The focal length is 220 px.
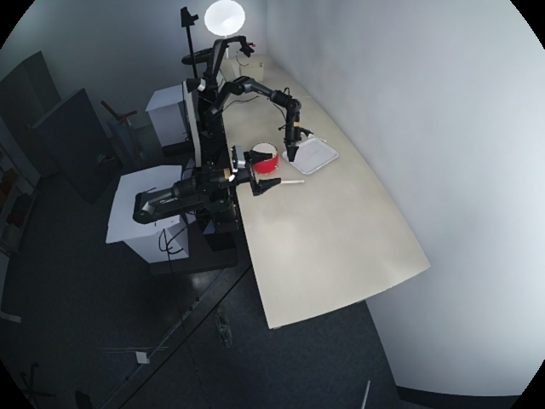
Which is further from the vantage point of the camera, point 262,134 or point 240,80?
point 262,134

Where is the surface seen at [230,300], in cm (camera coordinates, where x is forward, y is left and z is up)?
(135.7, 28.8, -65.4)

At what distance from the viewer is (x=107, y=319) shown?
1.173 meters

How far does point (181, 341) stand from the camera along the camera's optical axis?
1161 mm

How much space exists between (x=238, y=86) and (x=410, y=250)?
100.4 centimetres

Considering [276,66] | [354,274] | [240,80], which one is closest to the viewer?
[354,274]

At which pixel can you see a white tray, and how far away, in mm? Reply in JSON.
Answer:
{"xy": [304, 158], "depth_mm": 1080}

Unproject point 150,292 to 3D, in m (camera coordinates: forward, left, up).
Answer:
(1.348, 0.917, -0.661)

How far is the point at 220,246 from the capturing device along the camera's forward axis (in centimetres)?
139.5

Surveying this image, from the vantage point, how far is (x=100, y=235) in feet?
5.272

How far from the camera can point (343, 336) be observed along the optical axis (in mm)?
1197

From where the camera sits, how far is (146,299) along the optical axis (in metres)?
1.314

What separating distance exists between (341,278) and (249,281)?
874mm

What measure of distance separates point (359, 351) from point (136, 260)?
1816 millimetres

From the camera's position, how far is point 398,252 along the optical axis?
0.768 m

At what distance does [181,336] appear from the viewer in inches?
46.43

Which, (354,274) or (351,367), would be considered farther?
(351,367)

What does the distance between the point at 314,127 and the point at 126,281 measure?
180.4 cm
